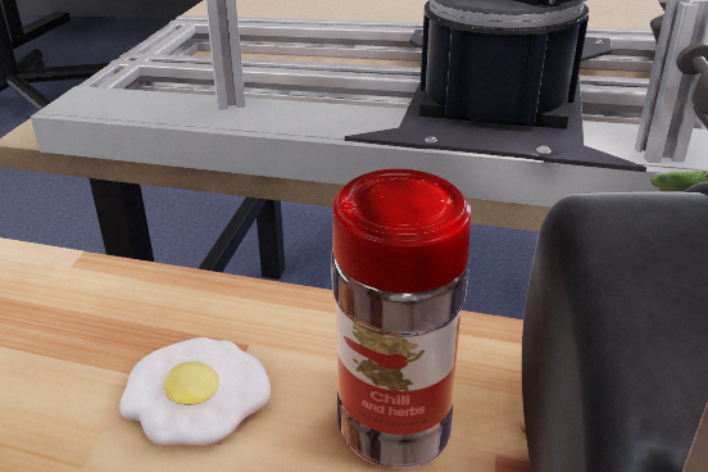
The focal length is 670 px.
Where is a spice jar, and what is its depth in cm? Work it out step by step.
Location: (416, 389)
Edge pixels: (337, 356), (455, 367)
Size in pixels = sqrt((455 - 337)^2 + (367 - 356)^2) = 119 px
True size: about 4.0 cm
Distance from the camera = focal length * true size / size in pixels = 670 * 4.0 / 119 = 22.5 cm
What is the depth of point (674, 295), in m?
0.153
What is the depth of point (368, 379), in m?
0.223
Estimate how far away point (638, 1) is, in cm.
74.3
